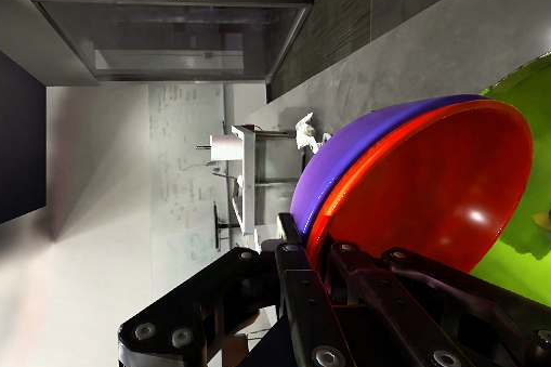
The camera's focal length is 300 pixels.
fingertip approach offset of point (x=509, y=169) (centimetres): 0.9
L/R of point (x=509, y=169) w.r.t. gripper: right
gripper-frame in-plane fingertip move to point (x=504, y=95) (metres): right: 0.142 and up: 0.071
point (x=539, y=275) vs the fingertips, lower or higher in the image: lower
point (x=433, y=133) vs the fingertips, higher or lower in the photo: higher
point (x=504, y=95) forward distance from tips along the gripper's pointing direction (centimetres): 5.1
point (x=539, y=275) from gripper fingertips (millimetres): 196
